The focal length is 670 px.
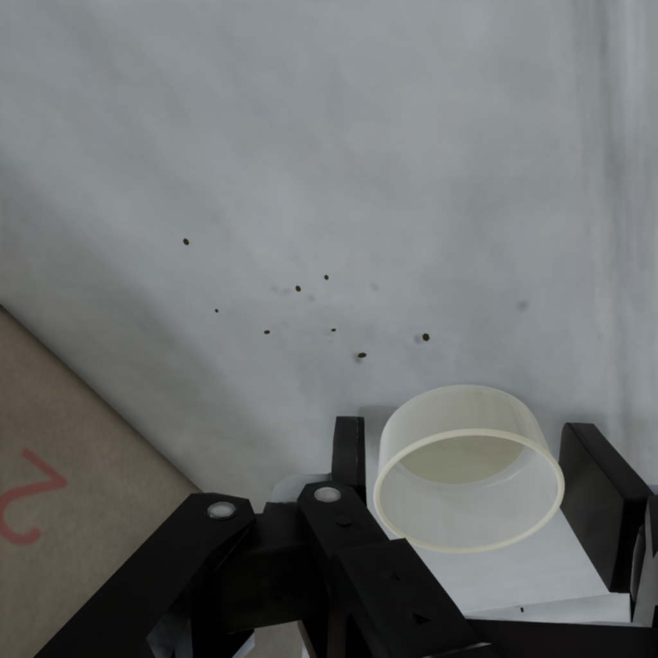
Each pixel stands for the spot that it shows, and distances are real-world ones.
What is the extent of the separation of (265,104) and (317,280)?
0.131 ft

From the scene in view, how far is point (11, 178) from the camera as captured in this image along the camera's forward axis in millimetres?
136

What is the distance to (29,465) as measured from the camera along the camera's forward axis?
14.5 centimetres

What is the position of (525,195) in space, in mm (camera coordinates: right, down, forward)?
(39, -27, 135)

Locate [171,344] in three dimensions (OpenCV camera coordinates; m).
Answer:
(-0.038, 0.004, 0.161)

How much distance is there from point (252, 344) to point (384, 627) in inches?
3.42

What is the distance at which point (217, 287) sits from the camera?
5.93 inches

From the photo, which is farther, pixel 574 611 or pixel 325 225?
pixel 574 611

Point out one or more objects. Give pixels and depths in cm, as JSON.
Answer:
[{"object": "clear small lid", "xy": [480, 468], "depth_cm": 18.4}]

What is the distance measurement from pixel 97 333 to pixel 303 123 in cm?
7.2

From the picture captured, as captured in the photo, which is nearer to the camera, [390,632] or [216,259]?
[390,632]

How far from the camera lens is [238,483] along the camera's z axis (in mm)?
191

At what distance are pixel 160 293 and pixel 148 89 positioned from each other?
0.151 ft

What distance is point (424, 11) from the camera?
0.12 m

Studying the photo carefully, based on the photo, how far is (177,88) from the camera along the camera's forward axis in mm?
124

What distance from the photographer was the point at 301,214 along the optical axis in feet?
0.46

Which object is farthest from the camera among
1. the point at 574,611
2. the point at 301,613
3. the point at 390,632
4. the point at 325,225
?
the point at 574,611

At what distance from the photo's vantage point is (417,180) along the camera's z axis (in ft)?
0.44
